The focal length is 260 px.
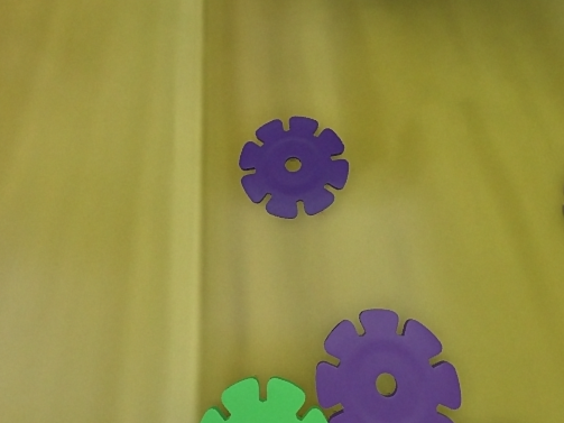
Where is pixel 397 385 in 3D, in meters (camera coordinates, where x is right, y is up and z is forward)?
(0.027, -0.040, 0.063)

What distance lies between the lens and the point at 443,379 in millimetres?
62

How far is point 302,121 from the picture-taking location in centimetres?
8.1

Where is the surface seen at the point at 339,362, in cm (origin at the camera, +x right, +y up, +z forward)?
(1.4, -3.6, 6.6)

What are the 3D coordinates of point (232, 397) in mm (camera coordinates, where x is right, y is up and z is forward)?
(-12, -43, 65)

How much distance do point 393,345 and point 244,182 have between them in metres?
0.057

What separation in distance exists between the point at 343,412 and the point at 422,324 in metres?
0.027

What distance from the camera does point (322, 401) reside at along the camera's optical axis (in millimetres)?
63

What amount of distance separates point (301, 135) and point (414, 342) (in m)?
0.062

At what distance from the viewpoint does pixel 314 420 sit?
62mm

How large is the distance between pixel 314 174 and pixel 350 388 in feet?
0.177

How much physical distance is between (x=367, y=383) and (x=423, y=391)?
13 millimetres

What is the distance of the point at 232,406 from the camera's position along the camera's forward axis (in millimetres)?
64

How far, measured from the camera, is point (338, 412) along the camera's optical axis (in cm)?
6.3

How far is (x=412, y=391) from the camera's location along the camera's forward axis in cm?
6.3

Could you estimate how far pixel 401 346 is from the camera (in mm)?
65

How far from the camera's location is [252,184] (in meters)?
0.077

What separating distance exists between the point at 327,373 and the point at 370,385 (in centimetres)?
1.0
